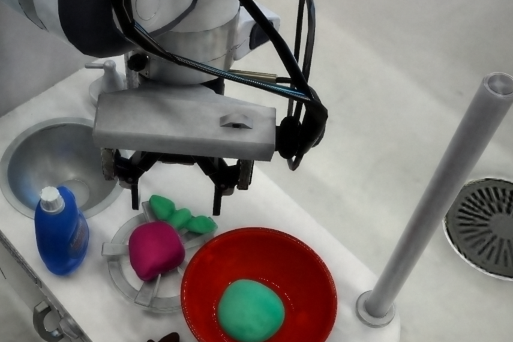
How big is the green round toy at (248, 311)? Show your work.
True size ≈ 6.8 cm
Opposite edges: (222, 294), (278, 330)
Size in the image = sqrt((278 - 222)^2 + (330 - 294)^2) = 67 px
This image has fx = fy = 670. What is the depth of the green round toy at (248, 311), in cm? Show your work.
Distance from the camera = focal length * true size / size in the image = 670 * 6.8 / 67 = 68.0 cm
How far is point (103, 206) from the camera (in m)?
0.82
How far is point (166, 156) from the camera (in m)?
0.62
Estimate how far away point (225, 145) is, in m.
0.49
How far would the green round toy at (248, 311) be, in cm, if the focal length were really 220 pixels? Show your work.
Distance from the camera = focal length * true size / size in the image = 220 * 6.8 / 67 = 22.3 cm
